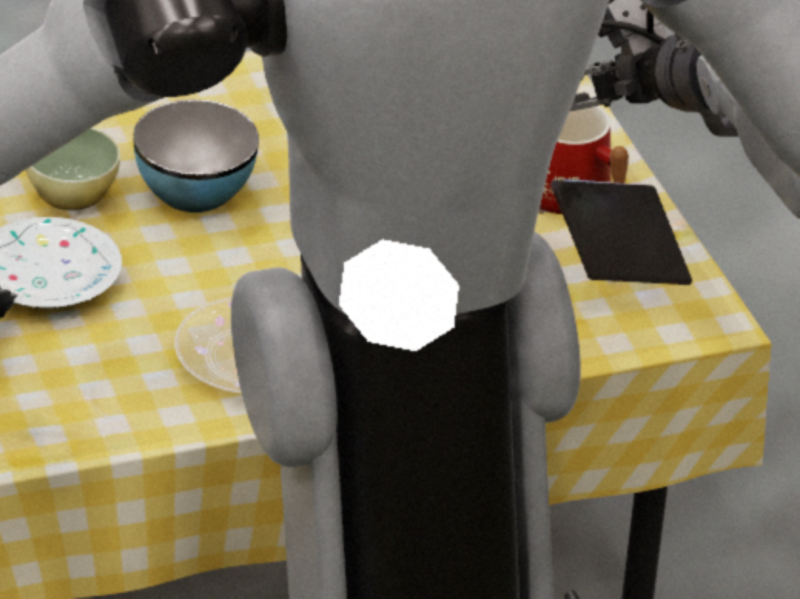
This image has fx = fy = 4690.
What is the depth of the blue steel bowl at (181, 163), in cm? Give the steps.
Actual size: about 11.7 cm
Edge pixels: (136, 155), (257, 155)
Apparent size = 257 - 136 = 121 px
Depth = focal length * actual size / apparent size = 4690 * 11.7 / 121 = 453.5 cm
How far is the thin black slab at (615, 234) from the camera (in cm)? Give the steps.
Actual size: about 9.0 cm
Edge pixels: (576, 250), (665, 214)
Apparent size = sqrt((665 - 576)^2 + (250 - 214)^2) = 96 px
Depth = focal length * actual size / apparent size = 4690 * 9.0 / 96 = 439.7 cm
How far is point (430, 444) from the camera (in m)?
3.882
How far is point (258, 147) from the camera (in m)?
4.543
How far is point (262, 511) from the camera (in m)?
4.348
